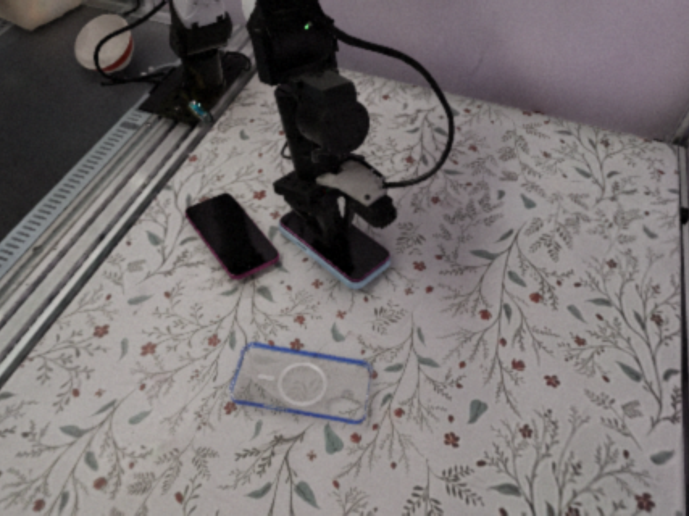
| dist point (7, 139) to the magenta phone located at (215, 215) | 37.4 centimetres |
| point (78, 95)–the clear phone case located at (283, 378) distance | 63.6 centimetres |
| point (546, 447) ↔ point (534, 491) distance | 5.0 centimetres |
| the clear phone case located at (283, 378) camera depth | 66.8 centimetres |
